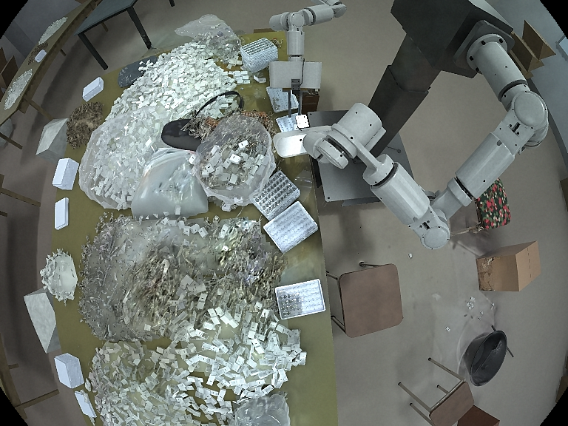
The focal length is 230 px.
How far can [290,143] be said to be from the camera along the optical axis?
48.5 cm

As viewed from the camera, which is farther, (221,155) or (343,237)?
(343,237)

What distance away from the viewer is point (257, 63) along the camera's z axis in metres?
0.795

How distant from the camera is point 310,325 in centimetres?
62.9

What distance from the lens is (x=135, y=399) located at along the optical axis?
1.658ft

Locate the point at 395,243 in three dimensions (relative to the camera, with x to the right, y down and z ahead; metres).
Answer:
(0.736, 0.203, 1.386)

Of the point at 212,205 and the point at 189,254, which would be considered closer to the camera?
the point at 189,254

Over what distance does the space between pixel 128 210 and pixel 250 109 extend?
590 millimetres

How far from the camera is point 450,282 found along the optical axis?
4.329ft

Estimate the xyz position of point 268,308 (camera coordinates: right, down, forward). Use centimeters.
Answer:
(-4.4, 27.3, 62.0)

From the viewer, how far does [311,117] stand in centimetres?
127.5

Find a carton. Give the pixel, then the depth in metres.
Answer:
[507,262], 1.013 metres

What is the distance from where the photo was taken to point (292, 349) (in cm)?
60.3

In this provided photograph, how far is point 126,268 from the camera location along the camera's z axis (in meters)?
0.585

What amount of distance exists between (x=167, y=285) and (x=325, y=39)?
244.4cm

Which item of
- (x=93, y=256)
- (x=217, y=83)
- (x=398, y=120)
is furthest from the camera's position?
(x=398, y=120)

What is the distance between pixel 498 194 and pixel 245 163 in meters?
1.504

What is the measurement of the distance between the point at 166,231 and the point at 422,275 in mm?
1530
